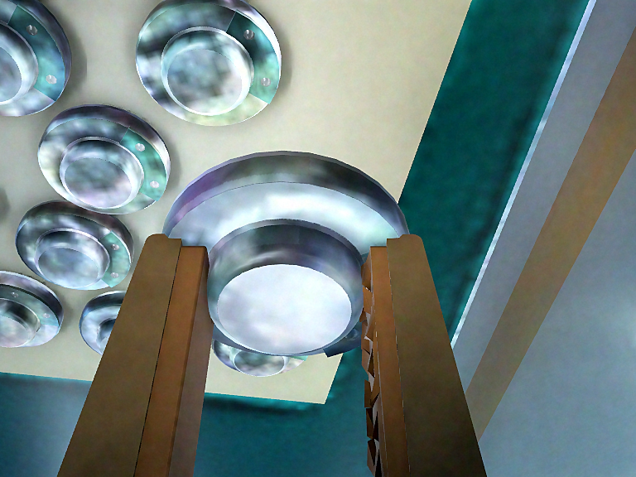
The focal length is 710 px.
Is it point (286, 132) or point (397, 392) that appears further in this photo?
point (286, 132)

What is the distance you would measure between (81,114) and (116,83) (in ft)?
0.038

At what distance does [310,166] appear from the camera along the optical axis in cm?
8.2

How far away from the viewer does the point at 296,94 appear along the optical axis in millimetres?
173

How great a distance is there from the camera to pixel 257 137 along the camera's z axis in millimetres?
182

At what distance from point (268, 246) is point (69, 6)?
10.5 cm

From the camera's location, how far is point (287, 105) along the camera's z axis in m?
0.175

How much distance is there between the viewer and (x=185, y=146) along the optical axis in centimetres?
18.5

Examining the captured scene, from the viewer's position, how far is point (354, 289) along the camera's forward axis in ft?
0.280

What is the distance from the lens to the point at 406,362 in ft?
0.238

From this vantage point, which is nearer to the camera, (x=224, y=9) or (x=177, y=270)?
(x=177, y=270)

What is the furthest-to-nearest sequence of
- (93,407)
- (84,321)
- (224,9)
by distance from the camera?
(84,321), (224,9), (93,407)

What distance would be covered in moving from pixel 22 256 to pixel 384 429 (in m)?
0.167

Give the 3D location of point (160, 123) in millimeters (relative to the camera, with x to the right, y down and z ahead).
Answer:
(-40, -29, 180)

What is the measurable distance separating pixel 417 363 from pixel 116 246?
0.480 ft

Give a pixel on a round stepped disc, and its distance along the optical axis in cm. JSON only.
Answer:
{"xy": [190, 69], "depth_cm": 15.5}

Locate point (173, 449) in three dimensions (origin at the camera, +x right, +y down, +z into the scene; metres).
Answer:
(-0.014, 0.020, 0.066)

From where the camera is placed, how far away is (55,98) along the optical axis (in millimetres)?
166
